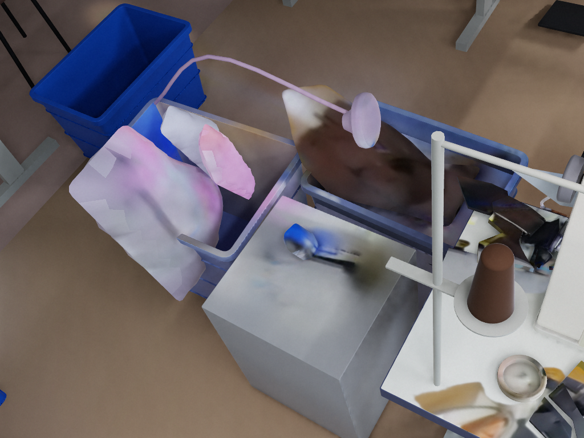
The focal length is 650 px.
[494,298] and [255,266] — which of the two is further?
[255,266]

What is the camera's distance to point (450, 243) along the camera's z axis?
1.741m

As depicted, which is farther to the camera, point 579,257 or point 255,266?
point 255,266

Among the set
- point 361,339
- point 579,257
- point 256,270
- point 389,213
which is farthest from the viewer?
point 389,213

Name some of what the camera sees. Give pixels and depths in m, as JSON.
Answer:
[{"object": "pink disc", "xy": [368, 114], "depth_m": 1.564}, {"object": "thread cone", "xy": [497, 293], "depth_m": 0.836}]

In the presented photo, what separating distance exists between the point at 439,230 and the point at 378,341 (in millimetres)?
875

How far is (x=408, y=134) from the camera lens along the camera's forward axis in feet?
6.437

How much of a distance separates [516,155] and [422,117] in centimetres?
29.0

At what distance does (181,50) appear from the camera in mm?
2631

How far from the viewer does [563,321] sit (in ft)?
4.003

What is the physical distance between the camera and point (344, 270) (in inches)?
64.97

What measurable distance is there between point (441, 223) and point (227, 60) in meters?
1.149

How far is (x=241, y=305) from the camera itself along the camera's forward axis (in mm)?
1645

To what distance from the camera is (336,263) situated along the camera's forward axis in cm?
166.6

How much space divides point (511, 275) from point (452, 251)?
61.2cm

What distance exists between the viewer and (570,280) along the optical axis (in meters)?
1.135

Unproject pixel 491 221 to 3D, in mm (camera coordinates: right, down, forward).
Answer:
(437, 6, 1431)

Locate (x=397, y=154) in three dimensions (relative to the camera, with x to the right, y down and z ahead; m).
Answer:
(0.301, -0.184, 1.858)
